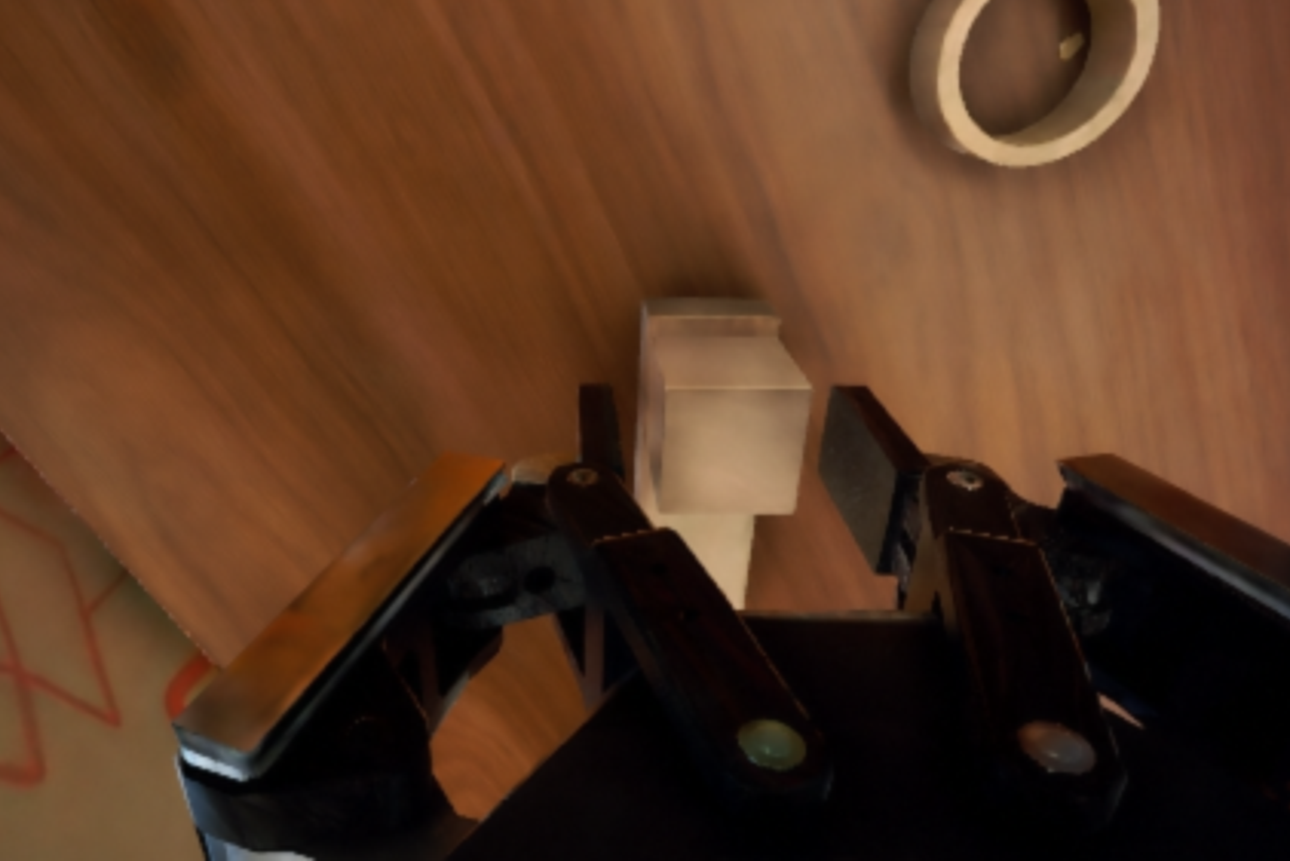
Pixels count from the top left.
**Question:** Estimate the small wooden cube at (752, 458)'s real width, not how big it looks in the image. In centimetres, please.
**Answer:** roughly 3.3 centimeters

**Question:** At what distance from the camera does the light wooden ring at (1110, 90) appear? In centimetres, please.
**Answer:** Approximately 15.5 centimeters.

